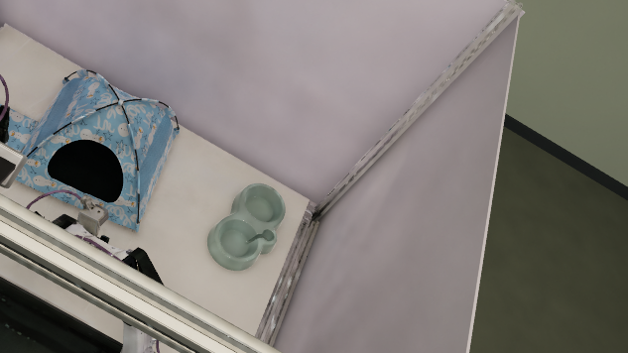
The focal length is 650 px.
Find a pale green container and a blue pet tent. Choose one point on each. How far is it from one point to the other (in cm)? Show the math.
Pale green container: at (249, 233), depth ≈ 192.2 cm
Blue pet tent: at (86, 158), depth ≈ 187.0 cm
Gap in the image plane ≈ 51.6 cm
Depth gap = 192.2 - 187.0 = 5.2 cm
Straight-line distance = √(gap in the image plane² + depth gap²) = √(51.6² + 5.2²) = 51.9 cm
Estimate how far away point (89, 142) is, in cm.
190.3
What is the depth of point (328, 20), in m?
1.635
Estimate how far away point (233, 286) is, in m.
1.842
